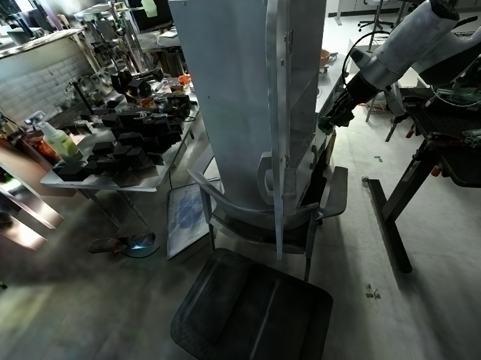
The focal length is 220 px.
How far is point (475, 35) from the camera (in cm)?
48.2
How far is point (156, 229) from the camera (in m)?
1.510
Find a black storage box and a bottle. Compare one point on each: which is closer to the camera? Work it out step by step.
Black storage box: at (277, 343), depth ≈ 80.7 cm
Bottle: at (56, 140), depth ≈ 105.1 cm
Comparison: 80.7 < 105.1
Closer: black storage box
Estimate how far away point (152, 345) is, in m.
1.057
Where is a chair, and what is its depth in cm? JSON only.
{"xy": [262, 236], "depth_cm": 92.2}
